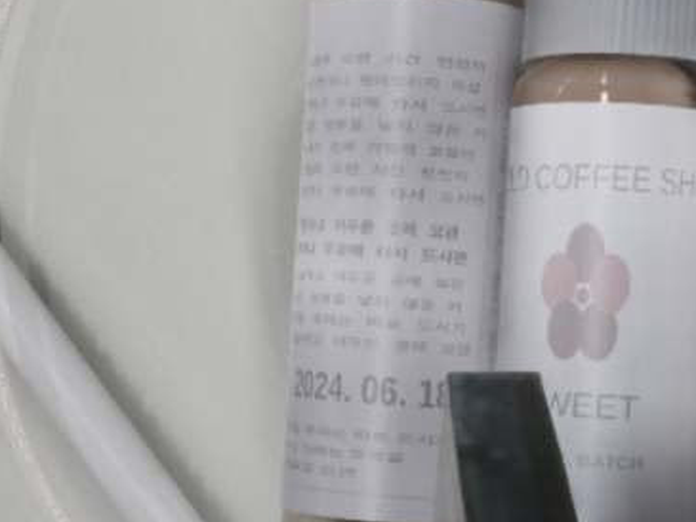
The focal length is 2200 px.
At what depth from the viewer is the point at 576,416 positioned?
0.729 ft

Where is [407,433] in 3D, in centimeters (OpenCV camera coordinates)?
(0.6, 1.8, 22.6)

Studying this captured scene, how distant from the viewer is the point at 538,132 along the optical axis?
0.227m

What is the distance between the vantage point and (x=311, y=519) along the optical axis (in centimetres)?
22.9

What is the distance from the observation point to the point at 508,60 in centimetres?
23.1

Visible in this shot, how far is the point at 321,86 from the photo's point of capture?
23.2 cm

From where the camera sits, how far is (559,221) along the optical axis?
0.224 metres

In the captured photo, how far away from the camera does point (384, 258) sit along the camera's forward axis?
0.742ft

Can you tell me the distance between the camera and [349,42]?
9.03 inches

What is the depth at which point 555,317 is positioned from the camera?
22.4 centimetres

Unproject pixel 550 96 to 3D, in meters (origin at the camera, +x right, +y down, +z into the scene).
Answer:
(0.021, -0.017, 0.226)

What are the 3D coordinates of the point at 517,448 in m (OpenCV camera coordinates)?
(0.012, 0.013, 0.152)
